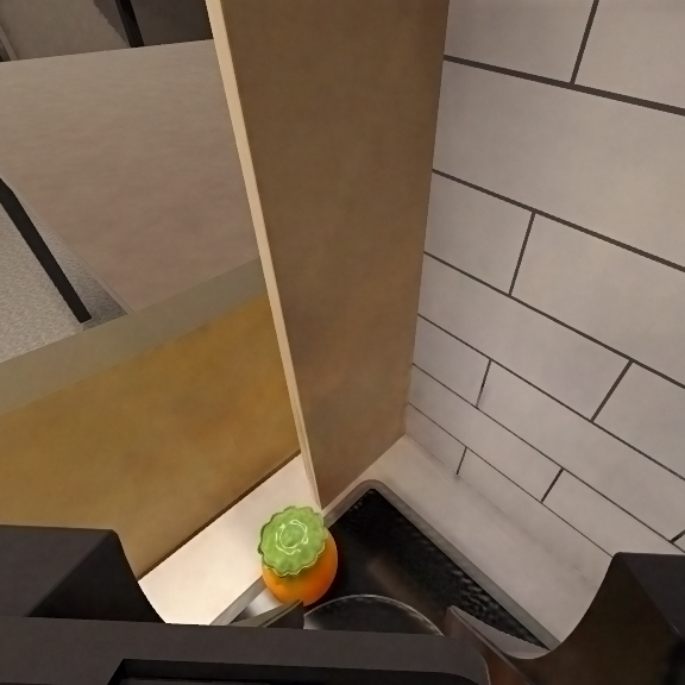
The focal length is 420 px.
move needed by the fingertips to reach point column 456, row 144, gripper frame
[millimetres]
right 28 mm, up 152 mm, forward 58 mm
